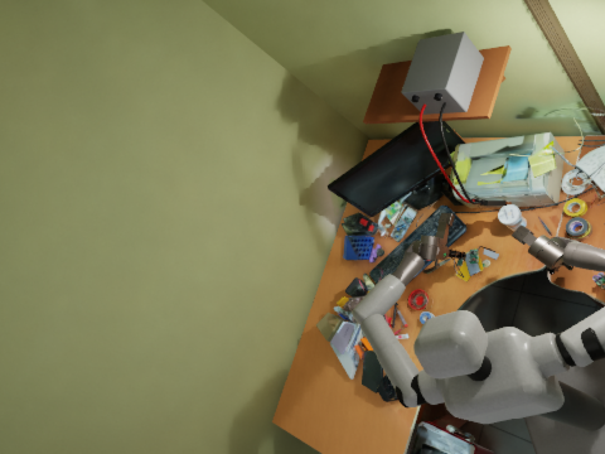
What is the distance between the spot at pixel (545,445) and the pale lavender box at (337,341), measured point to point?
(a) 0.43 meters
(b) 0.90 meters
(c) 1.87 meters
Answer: b
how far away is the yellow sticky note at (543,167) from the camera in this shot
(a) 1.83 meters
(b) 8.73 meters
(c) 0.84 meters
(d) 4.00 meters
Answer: a
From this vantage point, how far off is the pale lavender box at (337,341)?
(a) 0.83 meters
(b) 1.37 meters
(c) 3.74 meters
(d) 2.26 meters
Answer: d
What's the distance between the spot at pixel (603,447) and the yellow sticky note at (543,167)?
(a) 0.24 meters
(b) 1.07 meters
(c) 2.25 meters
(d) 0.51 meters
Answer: b
